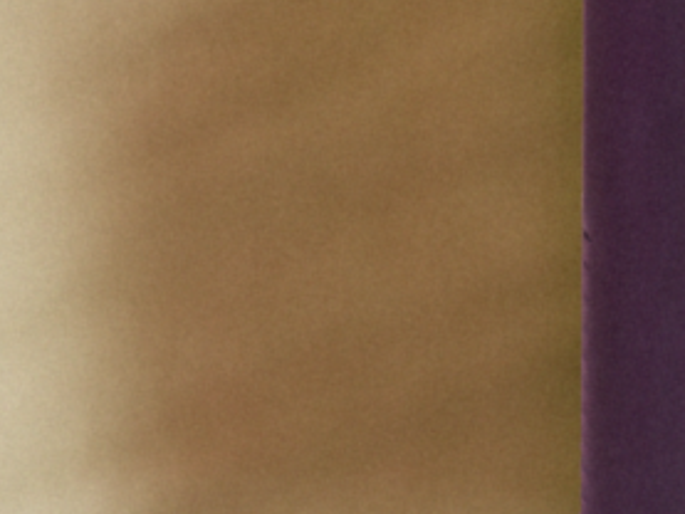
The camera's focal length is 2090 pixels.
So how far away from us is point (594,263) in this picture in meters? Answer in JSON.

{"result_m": 0.117}

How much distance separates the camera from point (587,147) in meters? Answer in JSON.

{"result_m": 0.115}

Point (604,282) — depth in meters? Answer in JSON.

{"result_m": 0.117}

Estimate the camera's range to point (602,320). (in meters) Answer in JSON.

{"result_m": 0.117}

